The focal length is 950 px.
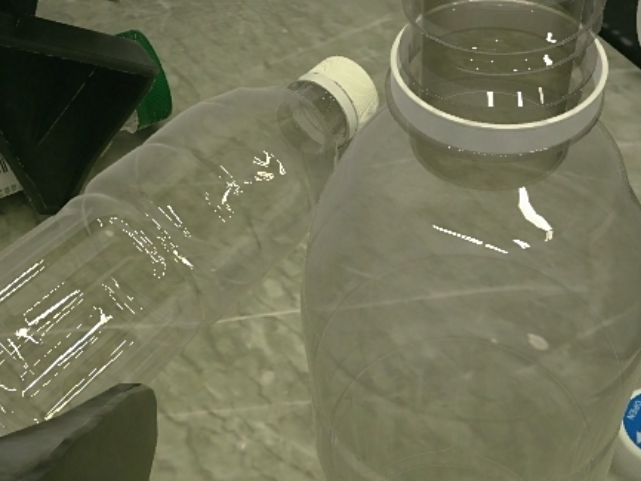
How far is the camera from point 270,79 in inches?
17.53

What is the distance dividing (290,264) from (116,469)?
0.224 m

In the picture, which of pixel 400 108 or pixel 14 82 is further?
pixel 14 82

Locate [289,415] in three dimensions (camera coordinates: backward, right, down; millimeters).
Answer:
(-314, -10, 58)

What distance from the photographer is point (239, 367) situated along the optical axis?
329 millimetres

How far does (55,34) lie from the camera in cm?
31.1

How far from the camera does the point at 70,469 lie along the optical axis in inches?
4.75

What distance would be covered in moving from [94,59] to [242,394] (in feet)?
0.397

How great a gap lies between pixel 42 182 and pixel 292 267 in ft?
0.325

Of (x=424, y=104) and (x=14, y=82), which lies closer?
(x=424, y=104)

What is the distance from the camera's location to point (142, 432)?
6.04 inches

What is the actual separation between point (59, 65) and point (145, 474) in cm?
21.0

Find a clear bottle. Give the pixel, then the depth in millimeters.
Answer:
(435, 284), 139 millimeters

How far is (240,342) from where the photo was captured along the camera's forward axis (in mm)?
337

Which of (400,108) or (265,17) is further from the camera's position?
(265,17)

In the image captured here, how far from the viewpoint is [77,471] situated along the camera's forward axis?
123 millimetres

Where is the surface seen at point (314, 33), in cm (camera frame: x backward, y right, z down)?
(-47.0, -0.3, -10.2)

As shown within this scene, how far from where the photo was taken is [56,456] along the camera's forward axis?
4.64 inches
